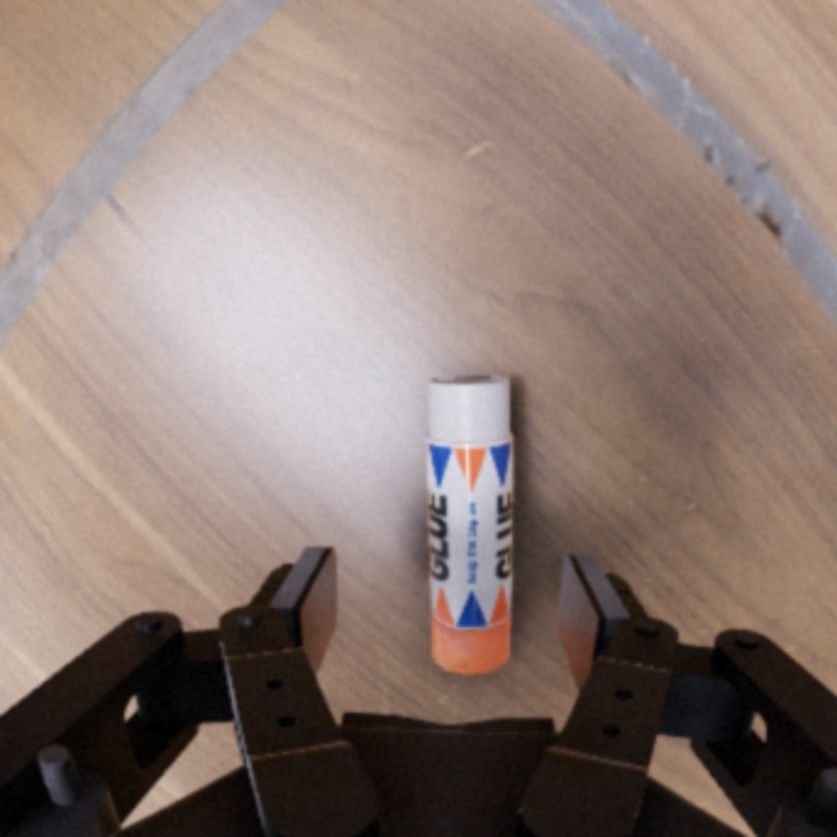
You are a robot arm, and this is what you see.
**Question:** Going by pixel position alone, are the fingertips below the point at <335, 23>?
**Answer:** yes

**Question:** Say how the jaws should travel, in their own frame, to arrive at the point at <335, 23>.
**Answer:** left: 39 mm, up: 171 mm and forward: 62 mm

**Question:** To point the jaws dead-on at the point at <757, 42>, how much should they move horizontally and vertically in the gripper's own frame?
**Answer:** right: 111 mm and up: 174 mm

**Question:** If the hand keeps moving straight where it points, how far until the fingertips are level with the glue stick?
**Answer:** roughly 36 mm

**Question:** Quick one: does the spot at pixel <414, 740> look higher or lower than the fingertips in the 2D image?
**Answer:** lower

